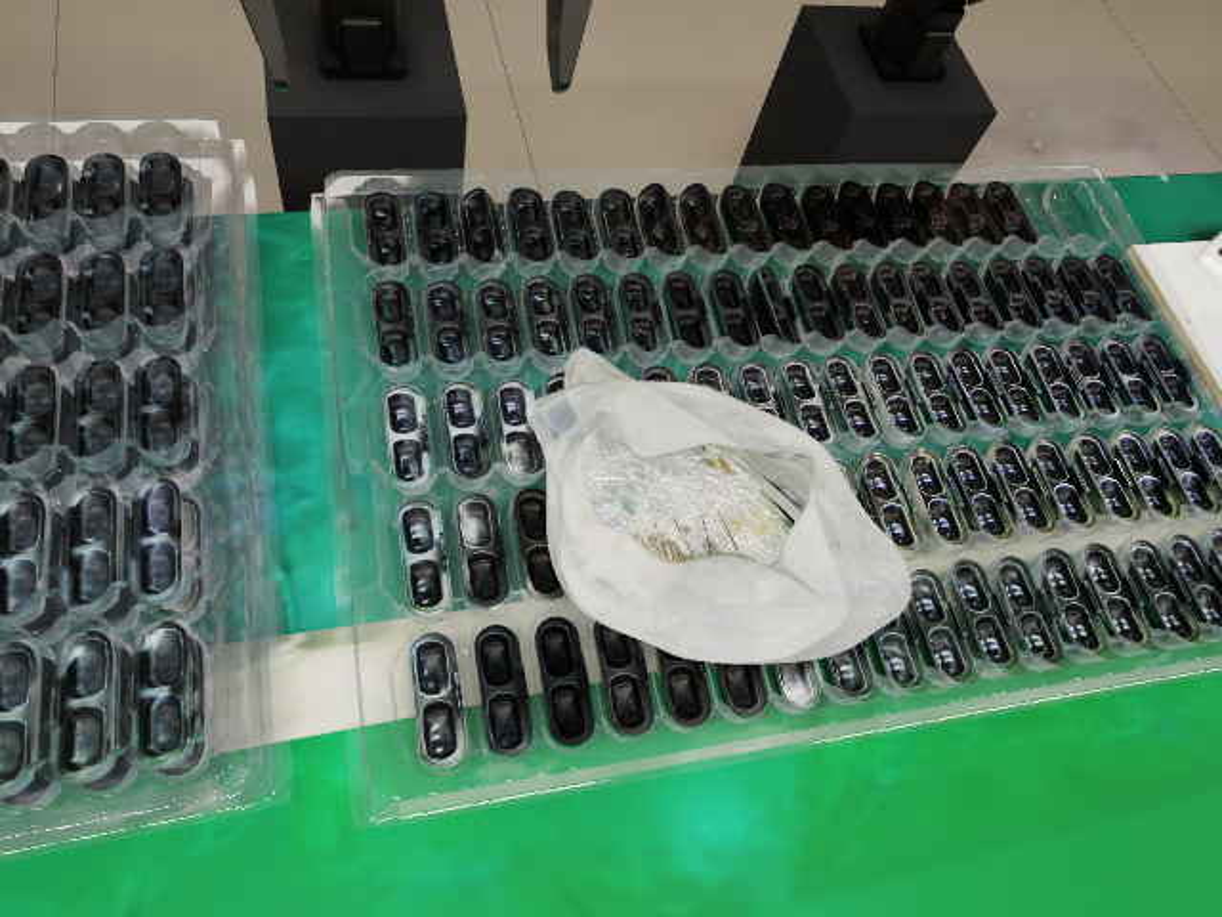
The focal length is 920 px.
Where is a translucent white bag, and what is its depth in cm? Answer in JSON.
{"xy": [823, 610], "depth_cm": 44.2}
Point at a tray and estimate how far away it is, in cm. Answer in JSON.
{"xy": [210, 463], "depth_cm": 45.0}
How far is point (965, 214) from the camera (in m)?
0.691
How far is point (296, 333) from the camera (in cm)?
55.9
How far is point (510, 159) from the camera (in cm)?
172.3
